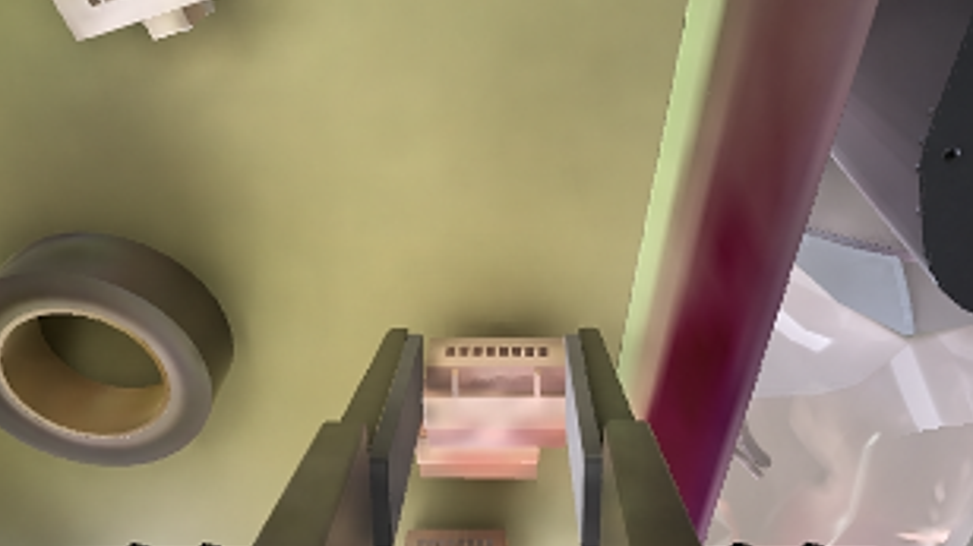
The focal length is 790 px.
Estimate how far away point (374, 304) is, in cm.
19.2
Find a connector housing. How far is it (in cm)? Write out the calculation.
Pixel: (516, 408)
Edges: (424, 392), (564, 392)
Size in pixels = 564 - 424 = 140 px
Actual size ≈ 2.9 cm
Depth = focal length × actual size / size in pixels = 790 × 2.9 / 140 = 16.4 cm
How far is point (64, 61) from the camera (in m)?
0.161
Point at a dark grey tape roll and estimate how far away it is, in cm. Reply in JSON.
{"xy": [162, 298], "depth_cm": 17.5}
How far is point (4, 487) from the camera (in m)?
0.225
